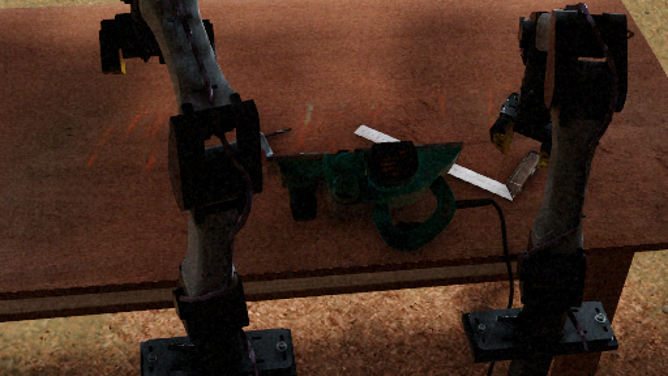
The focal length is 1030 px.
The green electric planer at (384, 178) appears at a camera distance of 5.0 feet.
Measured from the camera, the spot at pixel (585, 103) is 4.2 feet away.
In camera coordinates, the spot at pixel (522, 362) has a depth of 4.9 feet.
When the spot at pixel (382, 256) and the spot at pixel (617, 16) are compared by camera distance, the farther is the spot at pixel (382, 256).
